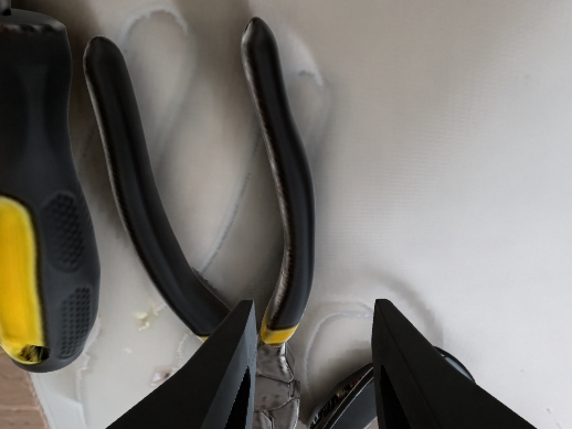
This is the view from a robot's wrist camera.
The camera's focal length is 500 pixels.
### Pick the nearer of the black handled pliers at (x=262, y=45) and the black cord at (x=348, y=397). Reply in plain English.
The black handled pliers sits closer.

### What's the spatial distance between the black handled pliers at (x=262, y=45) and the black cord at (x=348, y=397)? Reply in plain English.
I'd say 11.6 cm.

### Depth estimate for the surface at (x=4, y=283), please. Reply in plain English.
12.3 cm, roughly.

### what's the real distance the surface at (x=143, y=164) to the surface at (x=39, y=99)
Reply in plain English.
2.6 cm or so.

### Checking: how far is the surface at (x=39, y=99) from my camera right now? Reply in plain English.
Around 10.9 cm.

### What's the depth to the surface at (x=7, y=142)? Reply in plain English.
Its depth is about 11.1 cm.

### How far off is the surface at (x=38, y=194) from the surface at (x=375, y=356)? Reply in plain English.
About 8.5 cm.

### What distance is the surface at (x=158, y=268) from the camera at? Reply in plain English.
13.7 cm.

